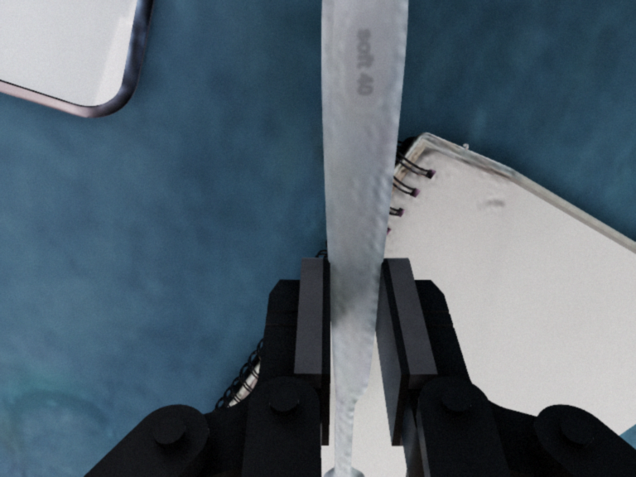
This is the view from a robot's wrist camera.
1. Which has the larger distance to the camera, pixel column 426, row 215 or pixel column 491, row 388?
Pixel column 491, row 388
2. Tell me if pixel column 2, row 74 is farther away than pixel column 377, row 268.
Yes
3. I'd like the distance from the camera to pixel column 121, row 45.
5.9 in
